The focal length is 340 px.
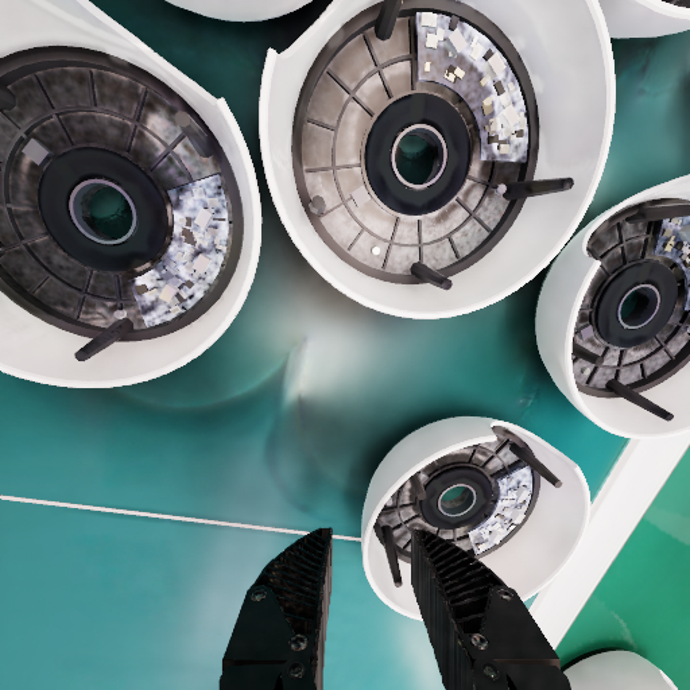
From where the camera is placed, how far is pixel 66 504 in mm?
178

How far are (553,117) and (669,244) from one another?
0.281 feet

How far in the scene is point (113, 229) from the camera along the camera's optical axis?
14.0cm

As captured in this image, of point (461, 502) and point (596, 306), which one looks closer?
point (596, 306)

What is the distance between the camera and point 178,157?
0.129 m

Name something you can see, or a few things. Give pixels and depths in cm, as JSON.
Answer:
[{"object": "white cover", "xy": [516, 97], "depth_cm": 13.3}]

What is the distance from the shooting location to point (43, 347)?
0.429ft

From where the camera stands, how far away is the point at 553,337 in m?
0.152

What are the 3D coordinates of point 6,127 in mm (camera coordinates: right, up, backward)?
(-118, 76, -120)

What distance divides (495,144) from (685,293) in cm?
12.8

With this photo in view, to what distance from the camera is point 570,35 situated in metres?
0.116

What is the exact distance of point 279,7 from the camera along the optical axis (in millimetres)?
105

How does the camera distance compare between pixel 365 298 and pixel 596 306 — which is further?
pixel 596 306

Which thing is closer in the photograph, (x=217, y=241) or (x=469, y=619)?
(x=469, y=619)

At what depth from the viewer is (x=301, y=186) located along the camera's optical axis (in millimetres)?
133

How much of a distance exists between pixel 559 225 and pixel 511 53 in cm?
6.6

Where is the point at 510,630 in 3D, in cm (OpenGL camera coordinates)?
(4.9, -8.4, -10.2)

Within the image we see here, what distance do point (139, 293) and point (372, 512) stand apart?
13.8cm
